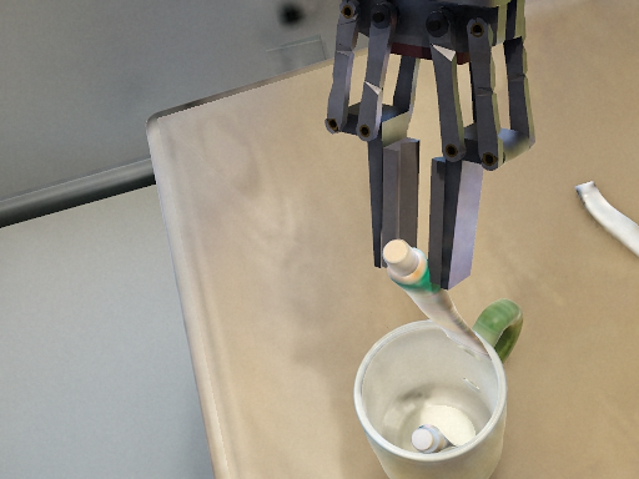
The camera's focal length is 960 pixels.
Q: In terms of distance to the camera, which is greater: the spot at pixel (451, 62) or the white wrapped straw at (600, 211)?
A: The white wrapped straw at (600, 211)
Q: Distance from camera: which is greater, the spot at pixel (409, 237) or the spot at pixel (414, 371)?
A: The spot at pixel (414, 371)
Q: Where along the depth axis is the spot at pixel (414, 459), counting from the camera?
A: 535 mm
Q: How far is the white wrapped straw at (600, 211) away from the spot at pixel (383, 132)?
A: 311 mm
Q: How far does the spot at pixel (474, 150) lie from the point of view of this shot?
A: 409 mm
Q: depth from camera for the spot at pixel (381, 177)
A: 448 mm
